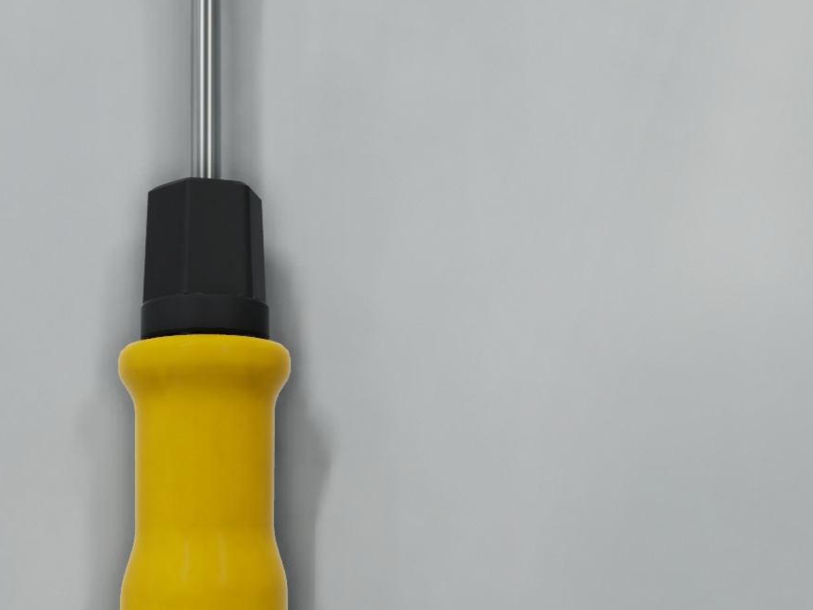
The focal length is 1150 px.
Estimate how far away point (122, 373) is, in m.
0.13
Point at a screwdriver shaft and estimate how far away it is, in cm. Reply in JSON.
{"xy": [223, 279], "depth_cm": 12.6}
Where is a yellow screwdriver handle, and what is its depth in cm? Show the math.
Location: (216, 458)
Endpoints: (135, 510), (273, 510)
Span in the image = 273 - 135 = 138 px
True span ≈ 1.5 cm
Depth = focal length * true span / span in the image = 1150 * 1.5 / 138 = 12.5 cm
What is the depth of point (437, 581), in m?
0.14
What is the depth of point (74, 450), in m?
0.14
